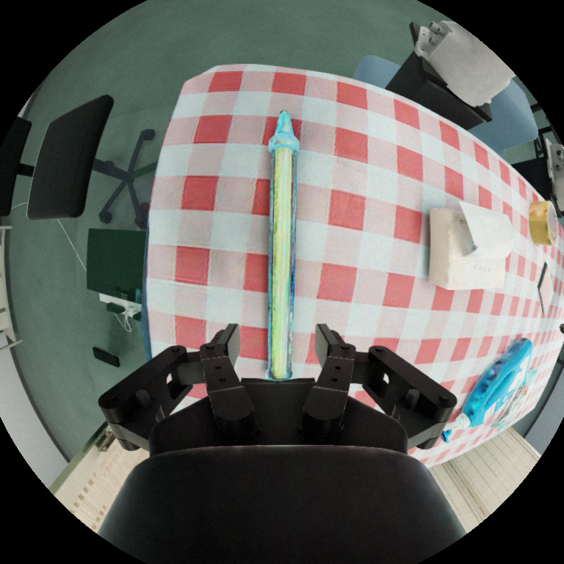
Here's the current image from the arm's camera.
Would the office chair at pixel (80, 144) be farther from the viewpoint than the tissue packet at pixel (491, 274)? yes
How far off is the blue detergent bottle at pixel (482, 404) from whoever took this picture in cm? 22.9
How much is the distance from the blue detergent bottle at pixel (482, 404) to the office chair at pixel (80, 144) in cm? 123.9
